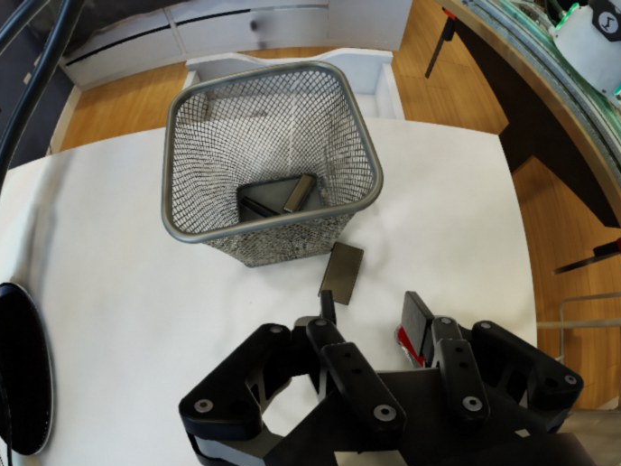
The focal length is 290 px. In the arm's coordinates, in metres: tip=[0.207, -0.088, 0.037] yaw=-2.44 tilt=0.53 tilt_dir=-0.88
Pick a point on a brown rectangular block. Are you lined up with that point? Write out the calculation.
Brown rectangular block: at (341, 282)
Going straight down, the gripper lands at: (355, 310)
Error right in the image ≈ -0.011 m
Error up in the image ≈ 0.021 m
Image right, in the arm's axes = (cos(yaw), sin(yaw)) = (cos(-2.44), sin(-2.44)) = (-0.764, -0.645)
Image up, in the arm's axes = (-sin(yaw), cos(yaw)) = (0.645, -0.764)
Move = error right × image right + error up × image up = -0.011 × (-0.764, -0.645) + 0.021 × (0.645, -0.764) = (0.022, -0.009) m
Goal = tip + move = (0.207, -0.088) + (0.022, -0.009) = (0.229, -0.097) m
Distance to move = √(0.022² + (-0.009)²) = 0.024 m
Lined up (within 0.02 m)? 0.024 ≥ 0.02, so no
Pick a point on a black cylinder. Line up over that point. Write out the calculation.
Black cylinder: at (248, 204)
Going straight down, the gripper lands at: (355, 310)
Error right in the image ≈ -0.084 m
Error up in the image ≈ 0.079 m
Image right, in the arm's axes = (cos(yaw), sin(yaw)) = (cos(-2.44), sin(-2.44)) = (-0.764, -0.645)
Image up, in the arm's axes = (-sin(yaw), cos(yaw)) = (0.645, -0.764)
Move = error right × image right + error up × image up = -0.084 × (-0.764, -0.645) + 0.079 × (0.645, -0.764) = (0.115, -0.006) m
Goal = tip + move = (0.207, -0.088) + (0.115, -0.006) = (0.322, -0.094) m
Distance to move = √(0.115² + (-0.006)²) = 0.115 m
Lined up already (within 0.02 m)? 0.115 ≥ 0.02, so no
